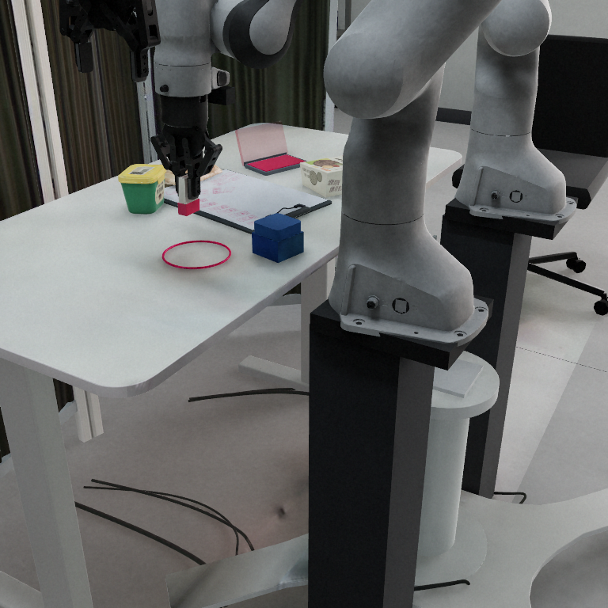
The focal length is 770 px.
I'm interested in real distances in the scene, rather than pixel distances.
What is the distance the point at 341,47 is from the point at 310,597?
0.925 m

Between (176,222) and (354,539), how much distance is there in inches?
25.52

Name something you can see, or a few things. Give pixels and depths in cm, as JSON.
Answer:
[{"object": "green tub", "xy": [146, 196], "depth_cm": 143.5}, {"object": "blue block", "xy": [280, 237], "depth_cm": 124.6}]

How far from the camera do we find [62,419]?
192.2cm

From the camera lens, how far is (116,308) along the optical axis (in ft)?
3.668

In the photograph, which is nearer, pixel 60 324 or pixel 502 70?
pixel 60 324

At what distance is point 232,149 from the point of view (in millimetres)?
1853

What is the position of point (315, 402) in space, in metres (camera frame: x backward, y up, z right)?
(-1.135, -0.146, 0.017)

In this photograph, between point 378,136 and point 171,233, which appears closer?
point 378,136

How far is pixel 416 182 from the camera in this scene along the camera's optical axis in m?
0.969

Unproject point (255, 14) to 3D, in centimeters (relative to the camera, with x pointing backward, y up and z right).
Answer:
(-109.5, 41.3, -6.9)

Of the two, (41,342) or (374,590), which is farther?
(374,590)

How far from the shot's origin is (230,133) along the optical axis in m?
1.982

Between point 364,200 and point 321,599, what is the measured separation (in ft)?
2.371

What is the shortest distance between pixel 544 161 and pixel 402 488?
2.121 ft

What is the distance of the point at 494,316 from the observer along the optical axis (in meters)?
1.490

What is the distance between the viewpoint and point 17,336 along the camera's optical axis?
104.4 cm

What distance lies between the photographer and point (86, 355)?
100.0 centimetres
